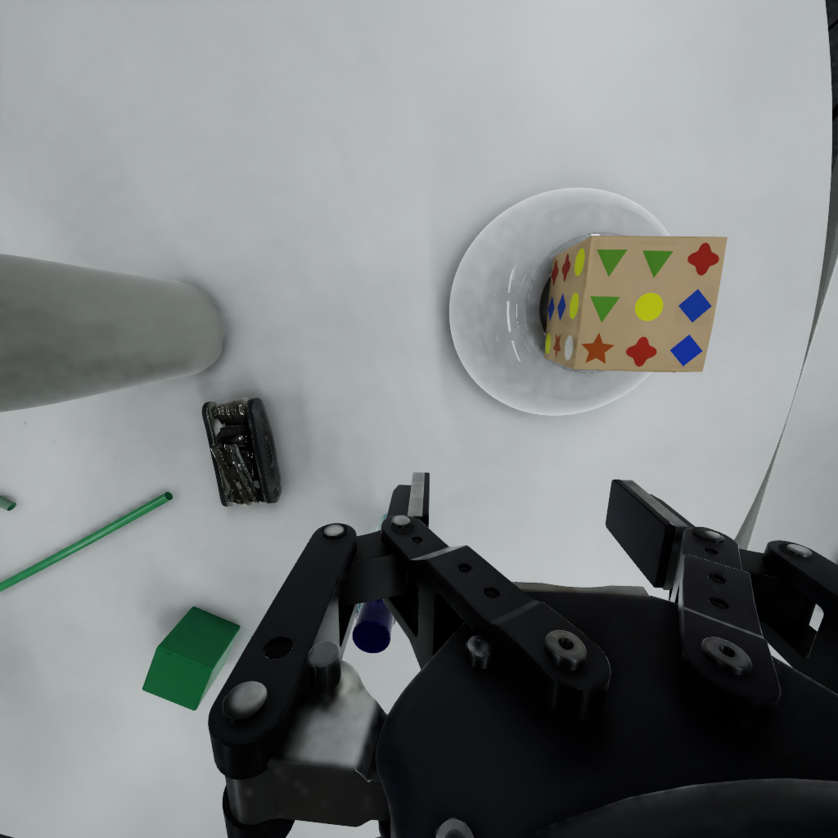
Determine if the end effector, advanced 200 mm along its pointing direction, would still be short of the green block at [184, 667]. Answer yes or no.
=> no
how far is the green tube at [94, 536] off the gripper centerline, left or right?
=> About 33.4 cm to the left, I think.
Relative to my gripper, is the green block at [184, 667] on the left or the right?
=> It's left for the green block at [184, 667].
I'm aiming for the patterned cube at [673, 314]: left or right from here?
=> The answer is right.
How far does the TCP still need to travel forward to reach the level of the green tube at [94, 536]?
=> 14.4 cm forward.
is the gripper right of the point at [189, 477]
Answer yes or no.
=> yes
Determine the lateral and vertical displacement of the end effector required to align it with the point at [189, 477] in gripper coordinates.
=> It's 24.3 cm to the left and 6.7 cm down in the gripper's frame.
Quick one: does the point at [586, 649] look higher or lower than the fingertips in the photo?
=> The point at [586, 649] is lower in the photo.
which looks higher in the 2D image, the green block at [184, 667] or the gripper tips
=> The gripper tips are higher in the 2D image.
